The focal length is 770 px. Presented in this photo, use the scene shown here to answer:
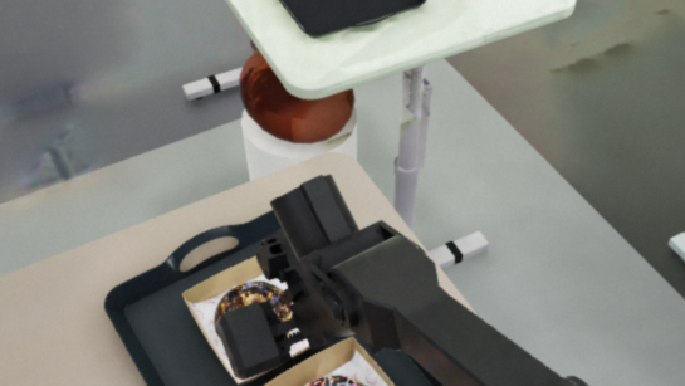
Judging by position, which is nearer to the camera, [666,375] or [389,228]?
[389,228]

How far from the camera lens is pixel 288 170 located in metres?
1.112

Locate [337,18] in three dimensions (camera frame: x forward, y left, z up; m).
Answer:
(1.427, 0.009, 0.319)

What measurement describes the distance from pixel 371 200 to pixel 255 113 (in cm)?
63.2

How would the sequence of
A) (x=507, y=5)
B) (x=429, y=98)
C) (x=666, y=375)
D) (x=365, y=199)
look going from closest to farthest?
(x=365, y=199)
(x=507, y=5)
(x=429, y=98)
(x=666, y=375)

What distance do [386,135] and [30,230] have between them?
3.572 feet

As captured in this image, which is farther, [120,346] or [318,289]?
[120,346]

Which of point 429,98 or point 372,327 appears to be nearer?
point 372,327

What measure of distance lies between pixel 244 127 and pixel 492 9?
0.604 meters

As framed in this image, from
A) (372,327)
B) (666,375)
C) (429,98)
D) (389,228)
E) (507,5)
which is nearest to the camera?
(372,327)

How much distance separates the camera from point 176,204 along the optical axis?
7.472 feet

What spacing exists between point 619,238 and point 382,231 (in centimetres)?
172.6

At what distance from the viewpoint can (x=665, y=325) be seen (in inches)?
77.65

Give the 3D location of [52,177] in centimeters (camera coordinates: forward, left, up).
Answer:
(236.1, 87.1, 4.5)

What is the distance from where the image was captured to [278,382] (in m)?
0.850

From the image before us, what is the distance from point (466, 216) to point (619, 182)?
494mm

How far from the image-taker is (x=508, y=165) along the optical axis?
2.367 metres

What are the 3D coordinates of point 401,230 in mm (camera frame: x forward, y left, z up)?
(1034, -79, -51)

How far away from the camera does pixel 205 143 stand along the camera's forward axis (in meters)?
2.446

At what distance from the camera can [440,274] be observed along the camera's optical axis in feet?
3.228

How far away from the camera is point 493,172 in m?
2.346

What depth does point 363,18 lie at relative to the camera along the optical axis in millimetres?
1426

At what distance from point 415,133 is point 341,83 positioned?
1.244 feet
